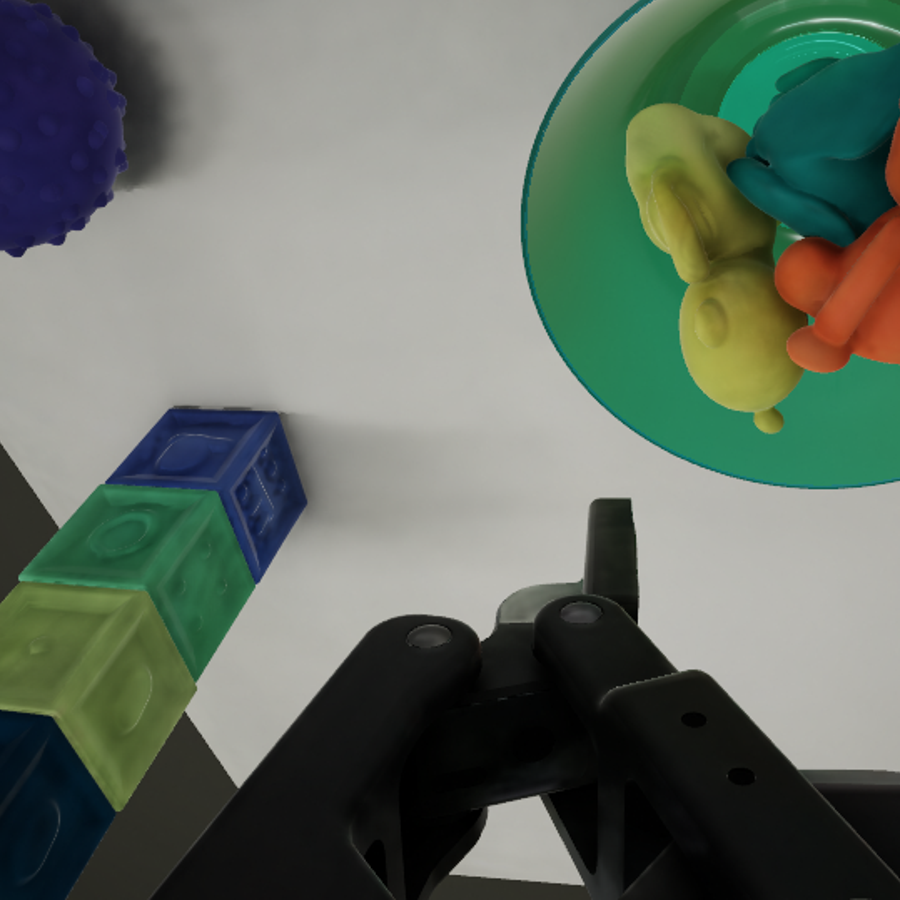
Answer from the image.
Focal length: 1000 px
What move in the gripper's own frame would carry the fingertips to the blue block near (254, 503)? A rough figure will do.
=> 7 inches to the left / 4 inches down / 9 inches forward.
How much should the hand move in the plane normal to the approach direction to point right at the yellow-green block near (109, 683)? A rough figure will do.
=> 8 inches to the left / 5 inches down.
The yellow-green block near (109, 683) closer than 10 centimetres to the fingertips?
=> No.
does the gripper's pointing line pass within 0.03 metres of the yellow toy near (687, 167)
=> No.
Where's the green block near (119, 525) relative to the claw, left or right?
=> Left.
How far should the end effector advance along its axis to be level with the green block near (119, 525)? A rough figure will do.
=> About 7 inches.
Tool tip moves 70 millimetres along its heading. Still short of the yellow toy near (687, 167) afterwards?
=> Yes.
